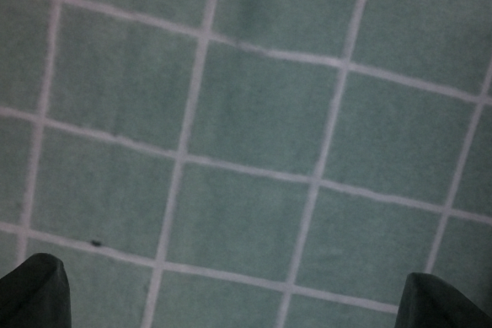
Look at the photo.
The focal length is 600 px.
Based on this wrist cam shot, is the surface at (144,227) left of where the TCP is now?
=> Yes
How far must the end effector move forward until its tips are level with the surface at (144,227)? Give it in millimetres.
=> About 85 millimetres, forward only.
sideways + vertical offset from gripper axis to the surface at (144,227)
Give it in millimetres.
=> The in-plane displacement from the gripper axis to the surface at (144,227) amounts to 37 millimetres left and 25 millimetres down.
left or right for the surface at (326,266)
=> Right.
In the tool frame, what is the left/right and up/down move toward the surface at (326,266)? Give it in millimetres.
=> Move the gripper 26 millimetres right and 40 millimetres down.
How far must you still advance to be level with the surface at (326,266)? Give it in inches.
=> The surface at (326,266) is 3.3 inches ahead.
